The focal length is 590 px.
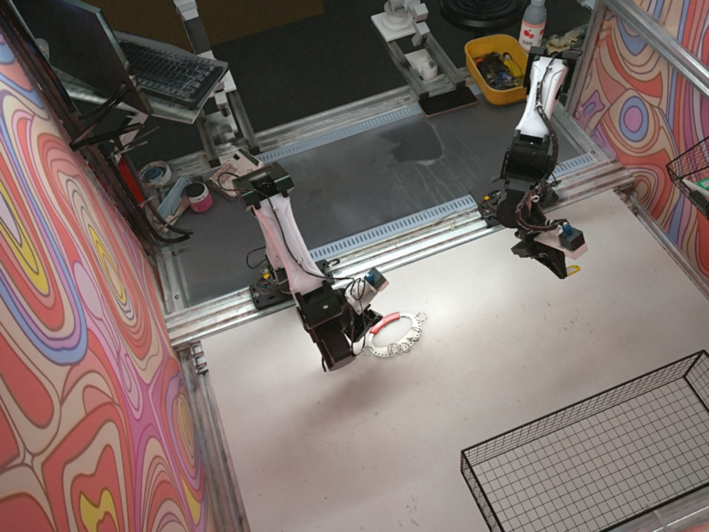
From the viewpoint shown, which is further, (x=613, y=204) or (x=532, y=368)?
(x=613, y=204)

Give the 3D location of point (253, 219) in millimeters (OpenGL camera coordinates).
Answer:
(-269, 124, -1554)

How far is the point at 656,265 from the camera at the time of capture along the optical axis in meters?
1.374

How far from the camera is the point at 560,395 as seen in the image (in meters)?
1.223

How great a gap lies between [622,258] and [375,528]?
0.838m

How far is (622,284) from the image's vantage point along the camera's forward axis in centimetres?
135.4

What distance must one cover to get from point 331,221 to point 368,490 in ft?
2.225

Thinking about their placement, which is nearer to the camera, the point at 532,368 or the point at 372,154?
the point at 532,368

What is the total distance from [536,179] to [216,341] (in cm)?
78.6

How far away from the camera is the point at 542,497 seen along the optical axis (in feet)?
3.665

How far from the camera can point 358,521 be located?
1120mm

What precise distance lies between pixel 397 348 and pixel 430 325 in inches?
3.80

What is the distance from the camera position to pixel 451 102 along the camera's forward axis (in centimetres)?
172.1

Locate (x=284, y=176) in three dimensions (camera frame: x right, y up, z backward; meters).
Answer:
(-0.121, 0.156, -1.022)

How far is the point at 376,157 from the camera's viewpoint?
1.640 meters

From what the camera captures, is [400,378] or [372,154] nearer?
[400,378]

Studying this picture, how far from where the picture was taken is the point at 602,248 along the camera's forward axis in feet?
4.632
